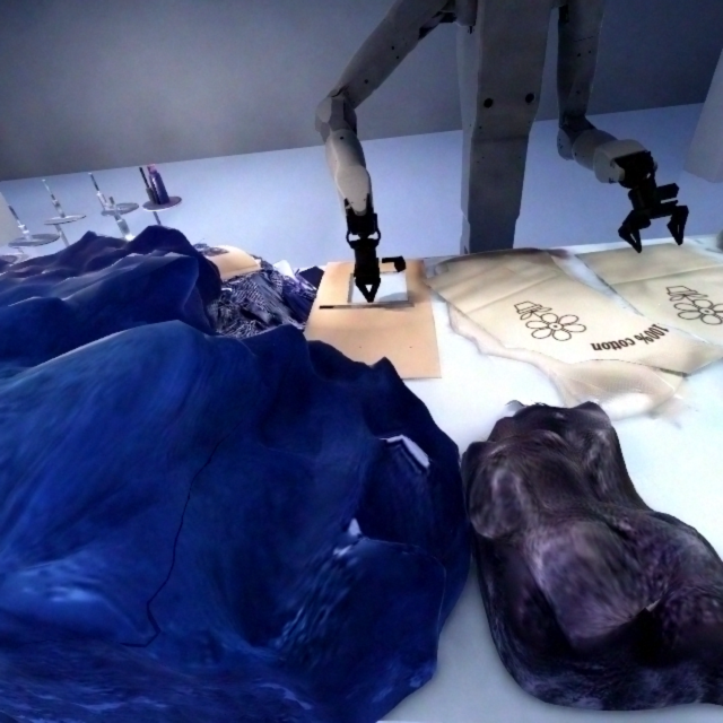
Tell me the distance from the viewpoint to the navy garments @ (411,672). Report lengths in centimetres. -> 46 cm.
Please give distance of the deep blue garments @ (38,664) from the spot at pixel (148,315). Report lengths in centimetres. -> 38 cm.
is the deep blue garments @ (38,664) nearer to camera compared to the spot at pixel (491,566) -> Yes.
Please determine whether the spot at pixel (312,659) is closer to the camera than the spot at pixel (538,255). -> Yes.
